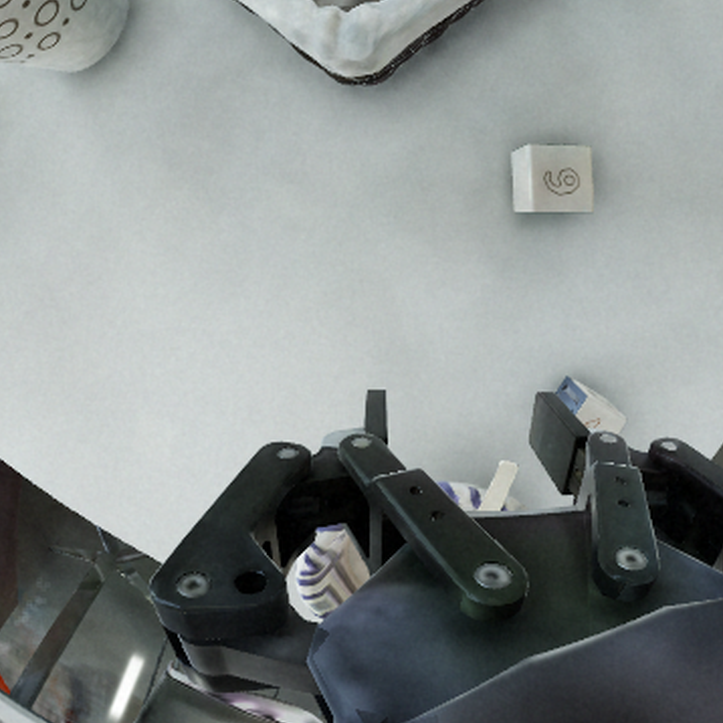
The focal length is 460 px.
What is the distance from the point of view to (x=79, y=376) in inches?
9.72

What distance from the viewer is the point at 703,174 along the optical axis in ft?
0.622

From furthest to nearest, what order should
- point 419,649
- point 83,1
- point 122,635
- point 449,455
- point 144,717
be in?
point 122,635, point 144,717, point 449,455, point 83,1, point 419,649

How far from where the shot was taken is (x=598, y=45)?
0.174m

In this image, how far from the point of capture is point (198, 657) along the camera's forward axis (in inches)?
2.56

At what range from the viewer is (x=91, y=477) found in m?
0.271

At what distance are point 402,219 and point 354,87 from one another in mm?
69

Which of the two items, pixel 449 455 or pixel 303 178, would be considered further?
pixel 449 455

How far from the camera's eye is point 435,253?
0.707 feet

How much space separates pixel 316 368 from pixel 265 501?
0.484ft

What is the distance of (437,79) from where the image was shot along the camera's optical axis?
188 millimetres

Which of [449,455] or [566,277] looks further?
[449,455]

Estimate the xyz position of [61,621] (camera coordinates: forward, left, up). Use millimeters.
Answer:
(860, 769, -644)

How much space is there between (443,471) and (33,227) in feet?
0.931

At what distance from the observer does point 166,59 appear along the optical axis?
18.8 cm

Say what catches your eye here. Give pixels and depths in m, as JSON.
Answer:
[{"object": "number cube", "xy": [544, 168], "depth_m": 0.171}, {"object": "patterned paper cup", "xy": [41, 1], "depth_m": 0.113}]

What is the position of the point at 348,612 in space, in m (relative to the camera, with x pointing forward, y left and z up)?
(0.066, 0.003, -0.040)

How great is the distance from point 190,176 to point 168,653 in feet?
6.189
